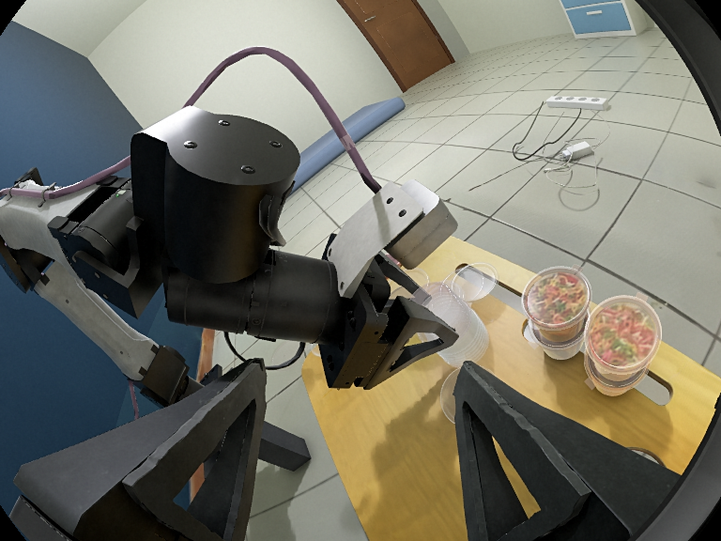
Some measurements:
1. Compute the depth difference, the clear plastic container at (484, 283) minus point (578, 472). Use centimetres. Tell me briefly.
The gap is 25.4 cm.
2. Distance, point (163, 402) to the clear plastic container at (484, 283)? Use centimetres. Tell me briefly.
Looks like 46.2 cm.
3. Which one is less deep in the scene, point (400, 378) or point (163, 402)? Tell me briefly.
Point (400, 378), I think.
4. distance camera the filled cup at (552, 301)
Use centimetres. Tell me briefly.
Around 17.7 cm.
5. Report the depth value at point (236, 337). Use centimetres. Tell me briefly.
110.1 cm.
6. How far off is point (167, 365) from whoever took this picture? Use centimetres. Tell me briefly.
About 35.1 cm.
